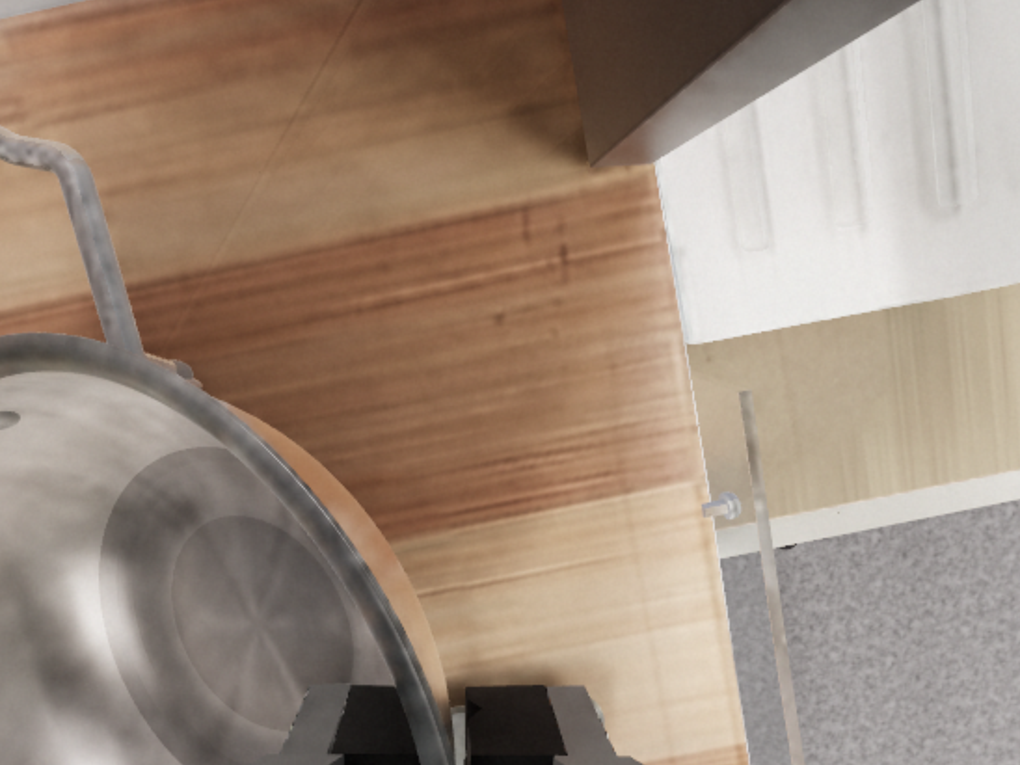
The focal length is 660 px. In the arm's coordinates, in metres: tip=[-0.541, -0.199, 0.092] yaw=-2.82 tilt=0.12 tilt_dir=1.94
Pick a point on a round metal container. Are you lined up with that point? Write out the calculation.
Round metal container: at (17, 620)
Spot straight below the gripper: (446, 564)
Gap right in the picture ≈ -0.072 m
Gap up in the picture ≈ 0.000 m
Picture right, in the arm's axes = (cos(yaw), sin(yaw)) = (cos(-2.82), sin(-2.82)) = (-0.949, -0.316)
Picture up, in the arm's axes = (-sin(yaw), cos(yaw)) = (0.316, -0.949)
Move = gap right × picture right + gap up × picture up = -0.072 × (-0.949, -0.316) + 0.000 × (0.316, -0.949) = (0.068, 0.023) m
Target = tip + move = (-0.541, -0.199) + (0.068, 0.023) = (-0.473, -0.176) m
Length of the move = √(0.068² + 0.023²) = 0.072 m
Lined up (within 0.02 m)? 0.072 ≥ 0.02, so no
